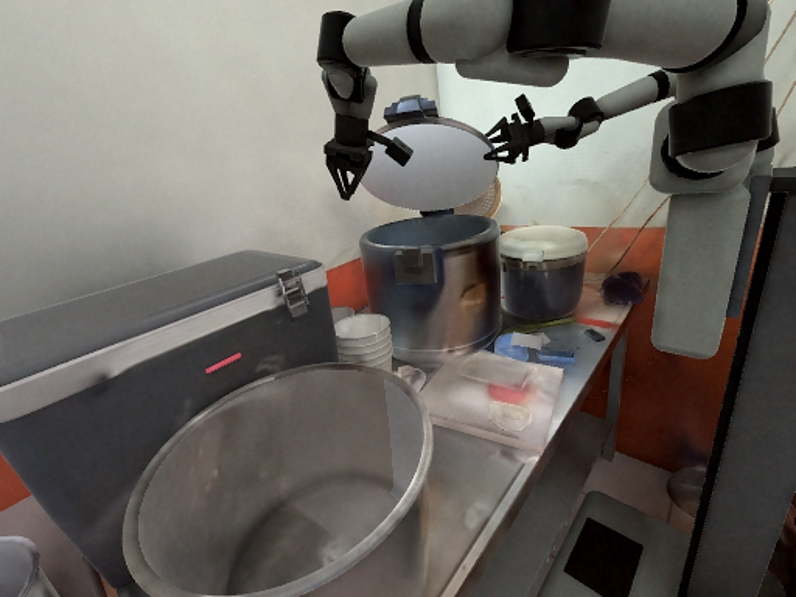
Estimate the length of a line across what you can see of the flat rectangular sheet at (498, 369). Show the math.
Physical span ~ 15.0 cm
Opposite edges: (466, 361), (528, 378)
Apparent span = sqrt((528 - 466)**2 + (378 - 361)**2) = 64 px
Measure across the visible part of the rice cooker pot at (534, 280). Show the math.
Physical span ~ 28.2 cm
Opposite edges: (544, 225), (544, 319)
Apparent span = 319 - 225 = 94 px
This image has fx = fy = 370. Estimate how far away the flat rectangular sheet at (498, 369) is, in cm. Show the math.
Distance from the camera = focal length * physical span / apparent span = 370 * 15.0 / 64 = 86.7 cm
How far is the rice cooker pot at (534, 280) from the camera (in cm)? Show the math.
Distance from the camera = focal length * physical span / apparent span = 370 * 28.2 / 94 = 111.0 cm
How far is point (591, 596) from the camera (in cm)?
95.5
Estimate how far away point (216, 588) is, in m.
0.493
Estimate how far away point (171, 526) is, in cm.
44.8
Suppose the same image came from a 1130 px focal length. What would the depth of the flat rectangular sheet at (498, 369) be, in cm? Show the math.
Distance from the camera = focal length * physical span / apparent span = 1130 * 15.0 / 64 = 264.8 cm
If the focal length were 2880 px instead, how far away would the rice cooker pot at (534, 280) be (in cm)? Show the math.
Distance from the camera = focal length * physical span / apparent span = 2880 * 28.2 / 94 = 864.0 cm
